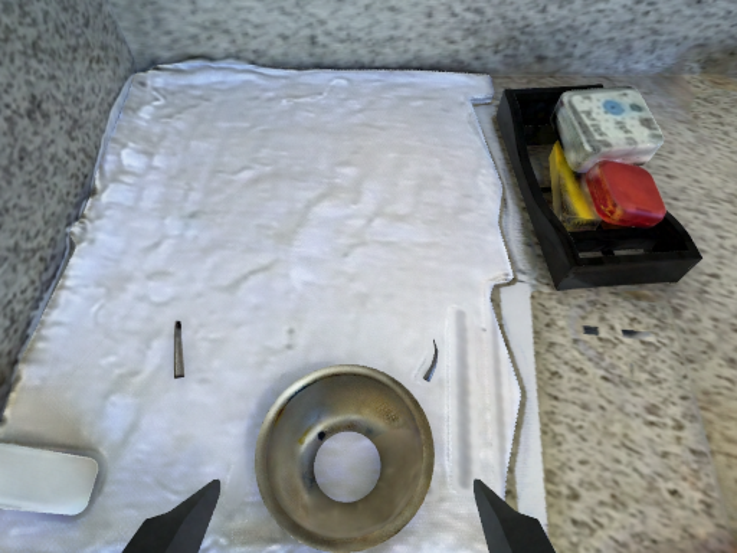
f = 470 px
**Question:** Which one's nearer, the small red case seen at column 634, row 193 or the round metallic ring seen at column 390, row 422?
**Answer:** Closer: the round metallic ring

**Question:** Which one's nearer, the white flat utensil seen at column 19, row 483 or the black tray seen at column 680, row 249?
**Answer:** Closer: the white flat utensil

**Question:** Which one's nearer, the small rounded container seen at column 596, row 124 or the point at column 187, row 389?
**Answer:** Closer: the point at column 187, row 389

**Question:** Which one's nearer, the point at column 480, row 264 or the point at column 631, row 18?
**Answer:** Closer: the point at column 480, row 264

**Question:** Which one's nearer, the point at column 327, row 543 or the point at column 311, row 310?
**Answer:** Closer: the point at column 327, row 543

